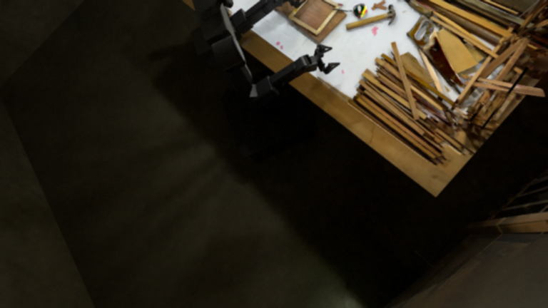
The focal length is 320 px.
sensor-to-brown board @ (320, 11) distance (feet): 5.9
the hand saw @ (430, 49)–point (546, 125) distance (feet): 3.3
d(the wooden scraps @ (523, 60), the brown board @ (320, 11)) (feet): 3.3
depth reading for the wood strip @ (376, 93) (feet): 5.2
